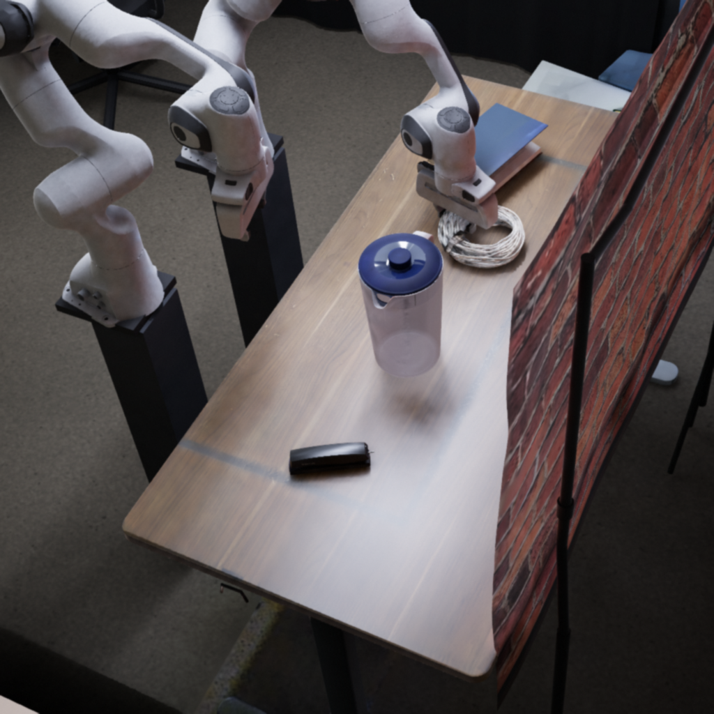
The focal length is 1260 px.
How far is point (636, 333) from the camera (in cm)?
243.8
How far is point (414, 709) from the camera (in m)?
3.00
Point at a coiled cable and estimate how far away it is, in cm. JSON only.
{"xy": [516, 241], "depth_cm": 271.0}
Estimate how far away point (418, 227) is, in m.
2.82
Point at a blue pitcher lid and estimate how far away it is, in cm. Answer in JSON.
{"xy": [389, 266], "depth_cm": 237.1}
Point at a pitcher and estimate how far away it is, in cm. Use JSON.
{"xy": [418, 329], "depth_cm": 241.3}
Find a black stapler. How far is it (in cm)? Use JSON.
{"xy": [323, 462], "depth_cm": 238.6}
